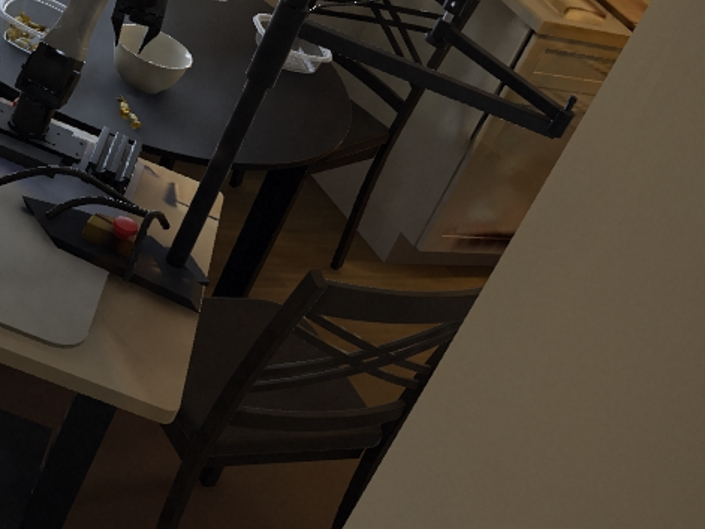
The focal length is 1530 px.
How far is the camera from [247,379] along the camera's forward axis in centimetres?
255.0

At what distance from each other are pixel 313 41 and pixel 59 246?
1.640ft

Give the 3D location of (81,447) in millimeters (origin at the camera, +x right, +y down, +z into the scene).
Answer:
(-451, 304, 2542)

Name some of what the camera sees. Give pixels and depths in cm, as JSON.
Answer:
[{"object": "emergency stop box", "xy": [116, 240], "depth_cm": 236.0}]

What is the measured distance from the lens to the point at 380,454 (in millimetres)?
2930

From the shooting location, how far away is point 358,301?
97.92 inches

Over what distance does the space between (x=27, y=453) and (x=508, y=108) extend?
41.49 inches

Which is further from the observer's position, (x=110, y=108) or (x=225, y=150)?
(x=110, y=108)

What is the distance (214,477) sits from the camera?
3.33 meters

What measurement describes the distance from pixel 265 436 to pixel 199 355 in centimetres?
22.4

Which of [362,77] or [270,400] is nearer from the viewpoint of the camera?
[270,400]

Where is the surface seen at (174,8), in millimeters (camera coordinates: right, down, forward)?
(-400, -575, 3441)

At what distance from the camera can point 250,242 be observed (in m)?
3.41

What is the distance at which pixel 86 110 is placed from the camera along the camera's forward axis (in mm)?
2863

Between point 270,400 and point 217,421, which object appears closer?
point 217,421

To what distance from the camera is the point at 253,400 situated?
2816 mm

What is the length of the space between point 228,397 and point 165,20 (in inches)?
43.50

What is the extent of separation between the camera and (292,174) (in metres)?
3.33
